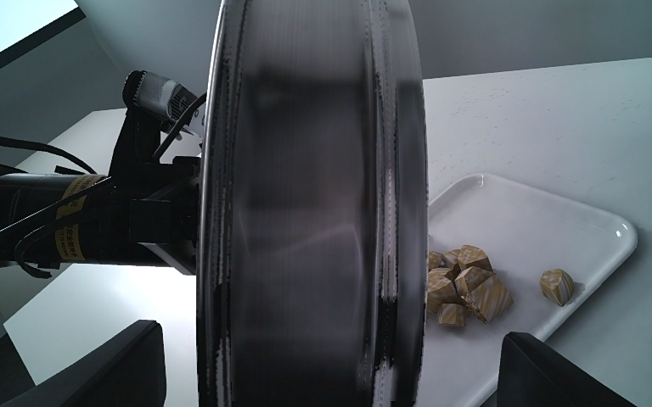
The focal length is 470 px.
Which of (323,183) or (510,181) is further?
(510,181)

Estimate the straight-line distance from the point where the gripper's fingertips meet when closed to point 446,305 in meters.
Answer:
0.29

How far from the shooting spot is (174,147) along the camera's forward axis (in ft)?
3.73

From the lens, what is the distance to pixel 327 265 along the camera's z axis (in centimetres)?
9.7

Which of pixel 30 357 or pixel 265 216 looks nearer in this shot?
pixel 265 216

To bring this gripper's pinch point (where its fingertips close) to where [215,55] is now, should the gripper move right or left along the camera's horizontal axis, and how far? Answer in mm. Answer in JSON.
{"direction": "left", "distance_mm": 26}

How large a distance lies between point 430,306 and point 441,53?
1006 millimetres

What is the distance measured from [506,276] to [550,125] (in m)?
0.23

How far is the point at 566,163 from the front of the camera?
0.47 metres

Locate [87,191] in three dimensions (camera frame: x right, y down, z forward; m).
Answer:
(-0.129, -0.007, 0.253)

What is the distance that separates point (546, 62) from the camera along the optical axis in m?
1.09

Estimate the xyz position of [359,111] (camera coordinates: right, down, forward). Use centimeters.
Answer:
(0.7, -2.0, 10.3)

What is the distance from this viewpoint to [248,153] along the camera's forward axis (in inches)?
3.89

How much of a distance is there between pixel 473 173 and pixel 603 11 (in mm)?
667

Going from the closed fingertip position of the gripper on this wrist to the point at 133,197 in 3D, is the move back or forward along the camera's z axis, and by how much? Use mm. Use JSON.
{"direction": "forward", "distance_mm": 161}

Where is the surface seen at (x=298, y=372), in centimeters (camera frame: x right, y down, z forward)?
(-0.6, 3.6, 10.0)

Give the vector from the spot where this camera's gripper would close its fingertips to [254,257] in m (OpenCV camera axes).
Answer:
(-0.017, -0.032, -0.019)

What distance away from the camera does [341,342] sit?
0.324 ft

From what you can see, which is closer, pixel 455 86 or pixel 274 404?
pixel 274 404

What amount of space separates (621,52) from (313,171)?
1.11 meters

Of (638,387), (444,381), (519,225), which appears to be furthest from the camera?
(519,225)

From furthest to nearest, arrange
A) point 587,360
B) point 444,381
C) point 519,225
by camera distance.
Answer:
point 519,225, point 444,381, point 587,360

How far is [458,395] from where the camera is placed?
0.34 metres

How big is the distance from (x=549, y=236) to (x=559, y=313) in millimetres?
86

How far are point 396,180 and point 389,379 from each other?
44 millimetres

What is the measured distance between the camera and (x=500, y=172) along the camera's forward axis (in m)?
0.51

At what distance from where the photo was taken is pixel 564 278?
1.171 ft
